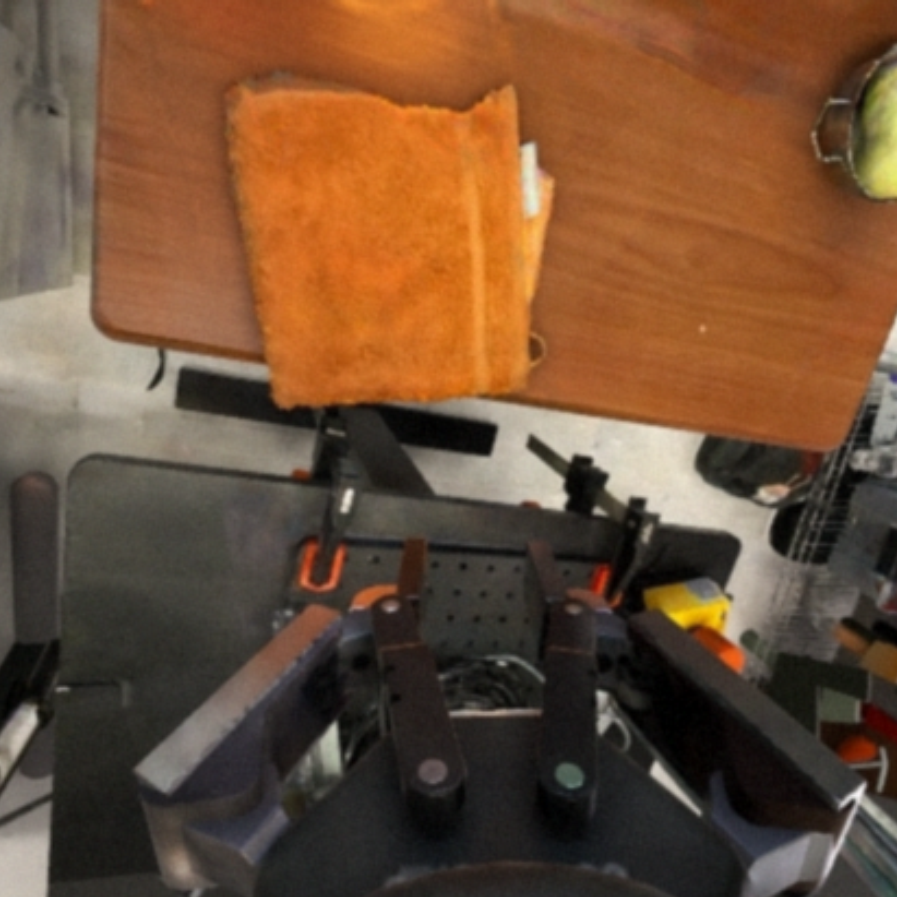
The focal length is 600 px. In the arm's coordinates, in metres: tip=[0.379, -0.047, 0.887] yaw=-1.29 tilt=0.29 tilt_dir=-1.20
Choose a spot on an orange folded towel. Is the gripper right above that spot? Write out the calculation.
Orange folded towel: pixel (343, 258)
Going straight down, the gripper lands at: (302, 306)
Offset right in the image ≈ -0.013 m (measured parallel to the ground, though from here the point appears right of the landing spot)
Offset up in the image ≈ 0.095 m
Image right, in the arm's axes = (cos(yaw), sin(yaw)) = (cos(-1.29), sin(-1.29)) = (0.277, -0.961)
Image up, in the arm's axes = (-sin(yaw), cos(yaw)) = (0.961, 0.277)
Move = offset right × image right + offset up × image up = -0.013 × (0.277, -0.961) + 0.095 × (0.961, 0.277) = (0.088, 0.039) m
New position = tip + move = (0.379, -0.047) + (0.088, 0.039) = (0.467, -0.008) m
Distance to move = √(0.088² + 0.039²) = 0.096 m
Lined up (within 0.02 m)? 0.096 ≥ 0.02, so no
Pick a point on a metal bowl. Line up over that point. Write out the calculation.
Metal bowl: pixel (836, 169)
Going straight down, the gripper lands at: (302, 306)
Offset right in the image ≈ 0.339 m
Offset up in the image ≈ 0.154 m
Image right, in the arm's axes = (cos(yaw), sin(yaw)) = (cos(-1.29), sin(-1.29)) = (0.277, -0.961)
Image up, in the arm's axes = (-sin(yaw), cos(yaw)) = (0.961, 0.277)
Move = offset right × image right + offset up × image up = 0.339 × (0.277, -0.961) + 0.154 × (0.961, 0.277) = (0.242, -0.283) m
New position = tip + move = (0.379, -0.047) + (0.242, -0.283) = (0.621, -0.330) m
Distance to move = √(0.242² + (-0.283)²) = 0.372 m
Lined up already (within 0.02 m)? 0.372 ≥ 0.02, so no
